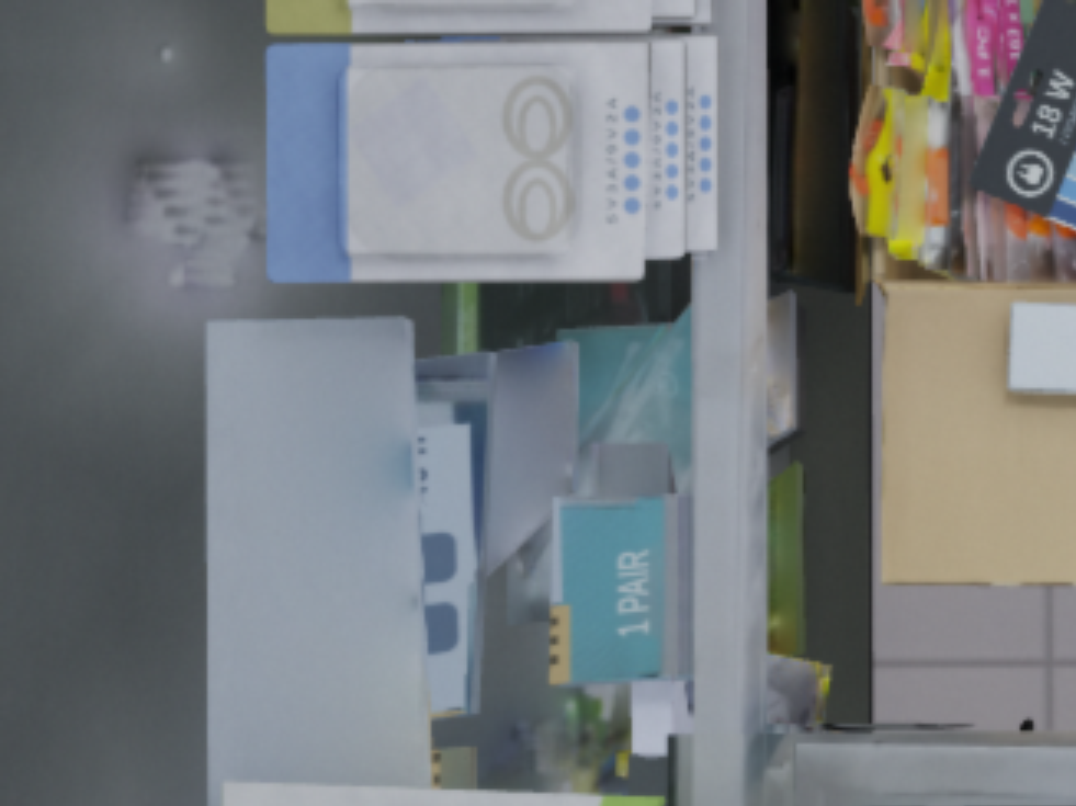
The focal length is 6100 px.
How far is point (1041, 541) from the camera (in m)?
3.196
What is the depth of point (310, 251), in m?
3.053
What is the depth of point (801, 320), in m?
3.450
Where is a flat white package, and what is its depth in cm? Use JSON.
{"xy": [435, 159], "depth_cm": 304.1}
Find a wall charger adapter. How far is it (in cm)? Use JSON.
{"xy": [1071, 356], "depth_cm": 317.2}
